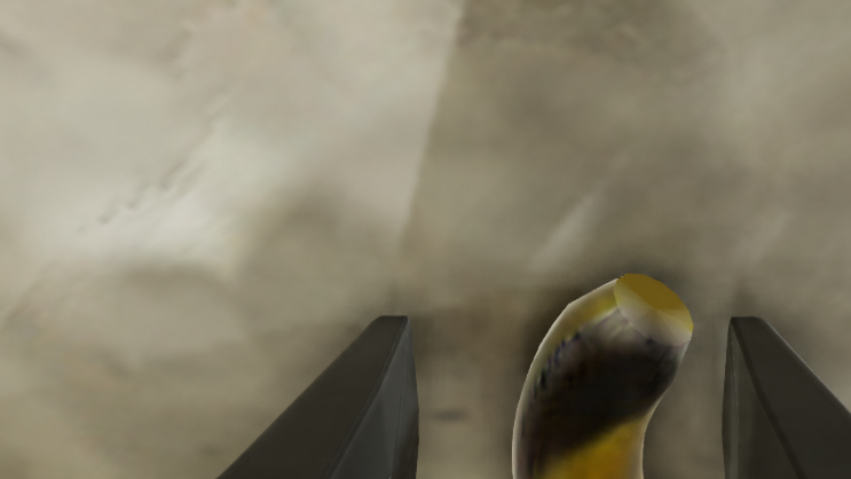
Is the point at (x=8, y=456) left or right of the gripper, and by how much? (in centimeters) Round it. left 6
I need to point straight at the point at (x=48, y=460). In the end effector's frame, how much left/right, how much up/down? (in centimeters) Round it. left 5, down 2
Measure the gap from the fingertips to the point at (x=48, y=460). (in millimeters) 59
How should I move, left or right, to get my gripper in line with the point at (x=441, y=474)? left
